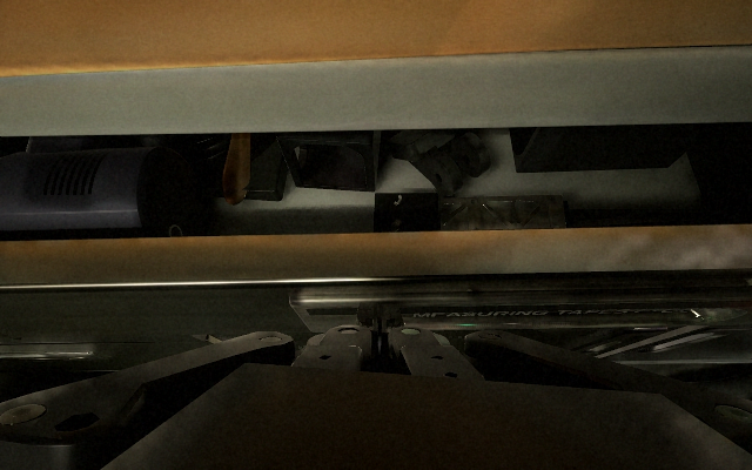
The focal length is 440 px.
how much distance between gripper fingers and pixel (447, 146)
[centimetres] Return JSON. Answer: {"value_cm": 12.5}
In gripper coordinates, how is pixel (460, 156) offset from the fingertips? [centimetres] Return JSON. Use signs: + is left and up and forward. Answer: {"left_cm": -4.4, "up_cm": 7.1, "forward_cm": 8.6}
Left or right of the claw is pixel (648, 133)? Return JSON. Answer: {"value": "right"}
